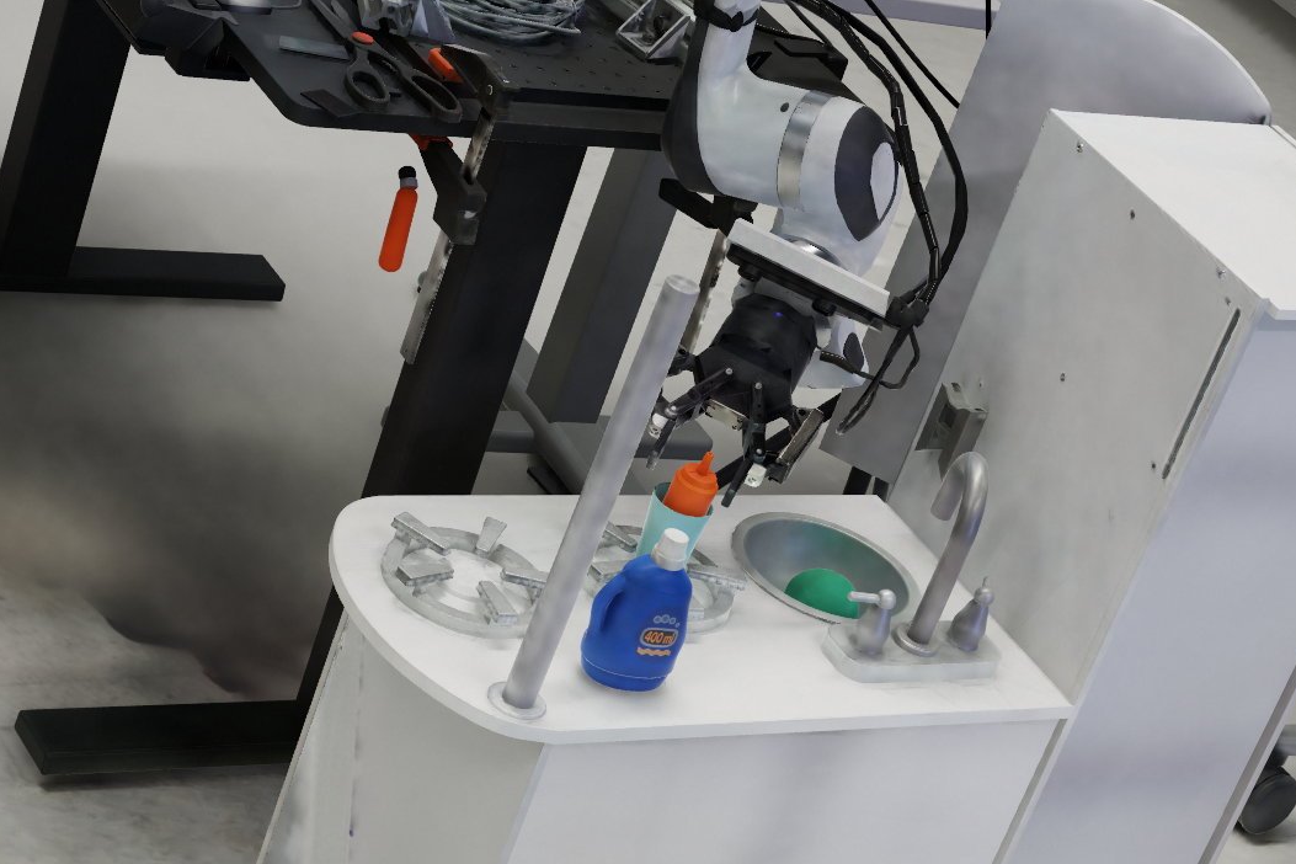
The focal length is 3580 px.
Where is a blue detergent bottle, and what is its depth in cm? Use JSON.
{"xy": [638, 596], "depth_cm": 260.6}
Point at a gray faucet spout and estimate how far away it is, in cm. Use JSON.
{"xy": [961, 483], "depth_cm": 283.7}
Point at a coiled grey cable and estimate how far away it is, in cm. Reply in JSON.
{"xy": [459, 11], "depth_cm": 290.8}
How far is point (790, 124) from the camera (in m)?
2.784
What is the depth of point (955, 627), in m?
2.845
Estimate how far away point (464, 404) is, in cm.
306.6
